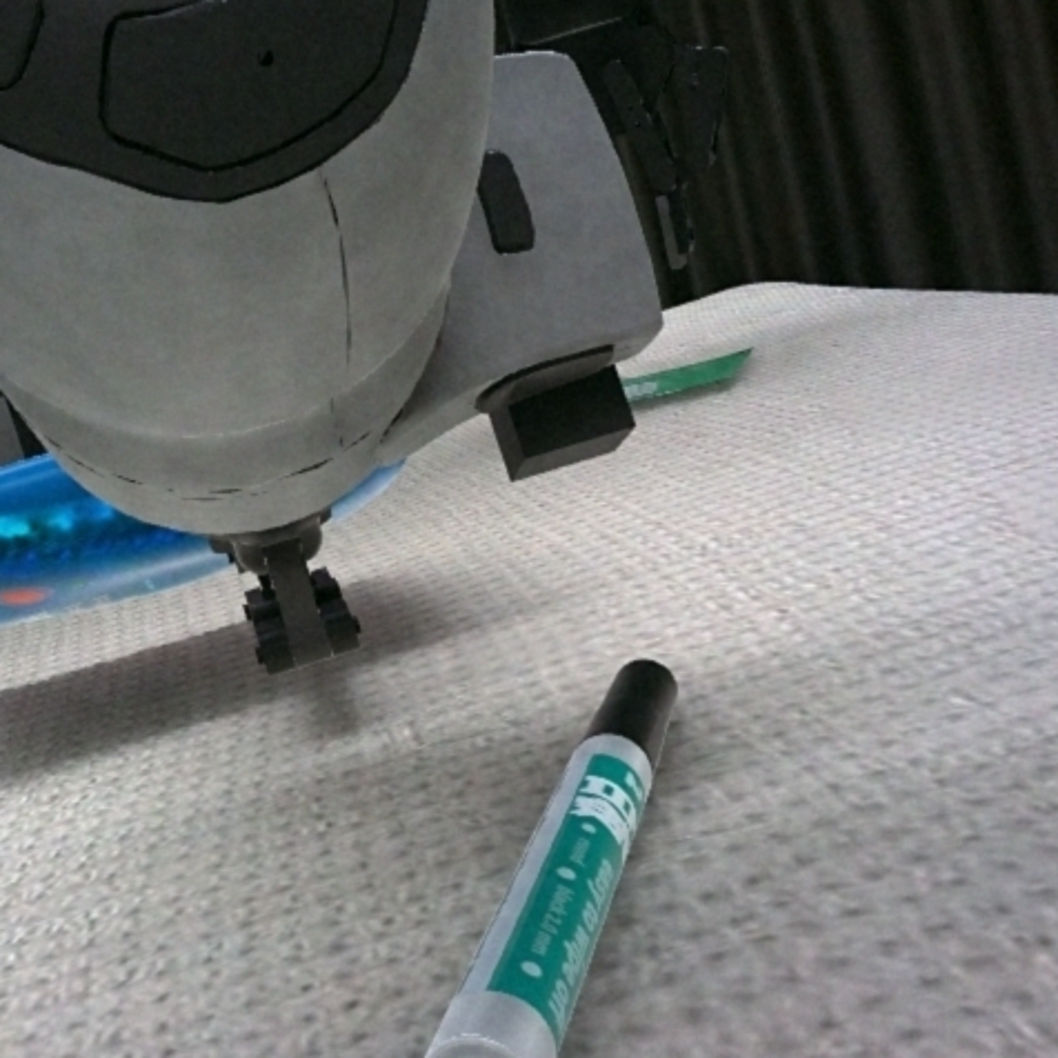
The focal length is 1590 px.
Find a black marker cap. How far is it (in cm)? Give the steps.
Pixel: (632, 696)
Opposite edges: (604, 697), (668, 724)
Size in pixels = sqrt((668 - 604)^2 + (724 - 697)^2) = 69 px
Real size: about 1.4 cm
Depth = focal length * real size / size in pixels = 1590 * 1.4 / 69 = 32.3 cm
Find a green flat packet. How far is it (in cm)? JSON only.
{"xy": [723, 365], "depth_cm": 78.4}
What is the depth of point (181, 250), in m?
0.174
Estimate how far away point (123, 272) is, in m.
0.177
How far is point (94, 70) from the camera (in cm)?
16.0
